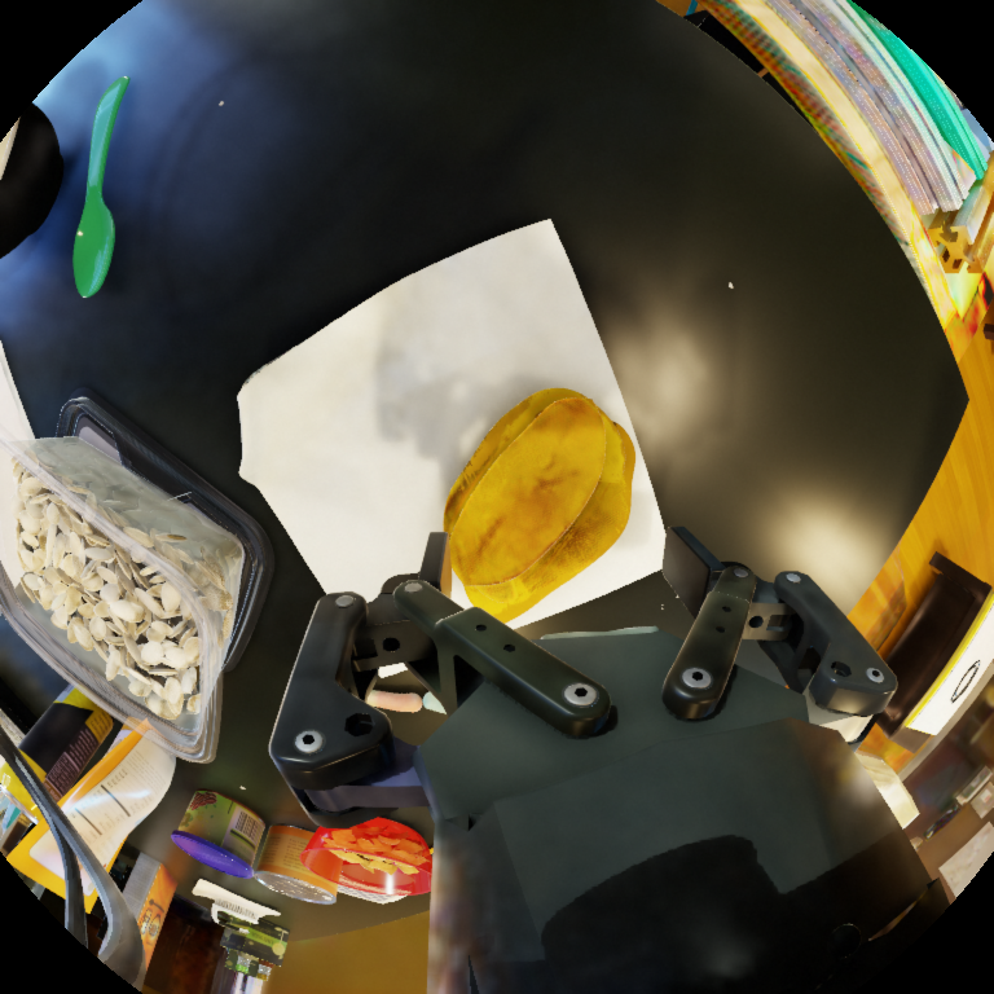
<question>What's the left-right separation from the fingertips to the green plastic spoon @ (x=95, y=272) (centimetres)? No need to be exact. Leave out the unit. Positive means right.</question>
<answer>-24</answer>
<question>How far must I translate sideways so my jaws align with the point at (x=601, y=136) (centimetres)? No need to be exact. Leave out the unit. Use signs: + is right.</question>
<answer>2</answer>
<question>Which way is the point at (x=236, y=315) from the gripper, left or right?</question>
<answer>left</answer>
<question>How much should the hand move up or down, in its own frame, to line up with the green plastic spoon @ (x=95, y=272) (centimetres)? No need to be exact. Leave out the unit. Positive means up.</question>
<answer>14</answer>
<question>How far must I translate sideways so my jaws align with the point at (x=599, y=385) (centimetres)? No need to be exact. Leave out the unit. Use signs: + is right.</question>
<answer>2</answer>
